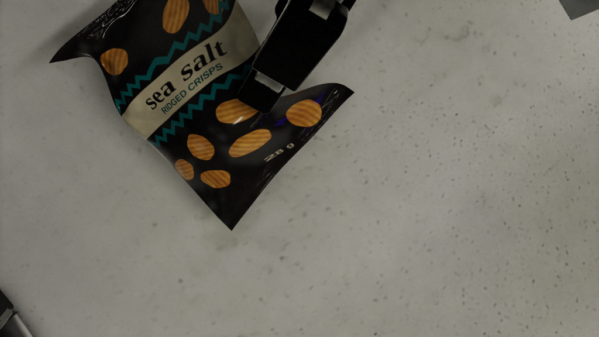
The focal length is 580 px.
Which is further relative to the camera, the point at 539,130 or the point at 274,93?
the point at 539,130

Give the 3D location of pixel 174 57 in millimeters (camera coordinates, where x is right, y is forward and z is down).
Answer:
(-79, 363, -70)

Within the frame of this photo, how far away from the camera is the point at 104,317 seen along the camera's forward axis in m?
0.45

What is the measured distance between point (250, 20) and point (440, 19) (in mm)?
151

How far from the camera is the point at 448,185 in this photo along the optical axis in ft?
1.52

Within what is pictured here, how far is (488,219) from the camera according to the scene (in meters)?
0.47

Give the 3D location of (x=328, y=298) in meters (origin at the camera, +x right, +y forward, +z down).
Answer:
(0.023, 0.458, 0.103)

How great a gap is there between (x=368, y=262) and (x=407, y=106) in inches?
5.04

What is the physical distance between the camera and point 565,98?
470mm

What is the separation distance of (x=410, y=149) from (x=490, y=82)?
0.277ft

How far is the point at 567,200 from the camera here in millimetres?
470

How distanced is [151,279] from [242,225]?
0.08 m

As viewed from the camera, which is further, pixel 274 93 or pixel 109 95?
pixel 109 95

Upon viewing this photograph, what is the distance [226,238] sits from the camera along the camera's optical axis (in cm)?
45.3

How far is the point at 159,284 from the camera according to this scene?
1.475ft

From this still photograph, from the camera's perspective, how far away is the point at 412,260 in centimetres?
46.2

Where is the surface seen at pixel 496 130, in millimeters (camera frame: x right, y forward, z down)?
(158, 466, -30)

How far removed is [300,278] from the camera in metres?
0.46

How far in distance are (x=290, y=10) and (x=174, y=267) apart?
0.26 m

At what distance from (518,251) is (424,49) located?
0.18 metres

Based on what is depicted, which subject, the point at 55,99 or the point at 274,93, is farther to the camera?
the point at 55,99
